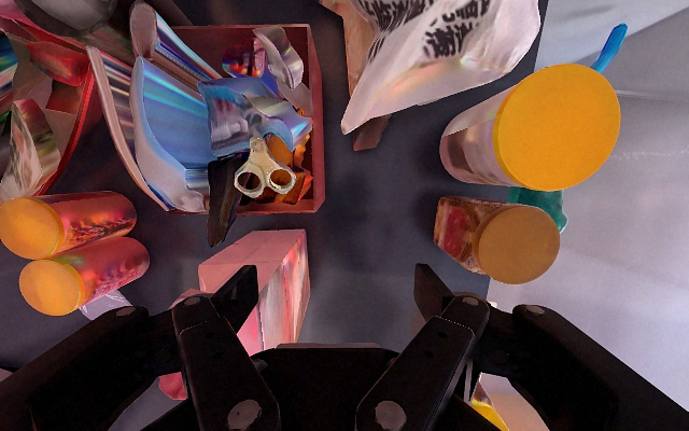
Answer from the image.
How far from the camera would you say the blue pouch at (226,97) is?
20.3 cm
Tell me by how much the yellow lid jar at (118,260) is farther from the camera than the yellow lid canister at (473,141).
6.7 cm
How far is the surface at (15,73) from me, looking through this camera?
24.6 cm
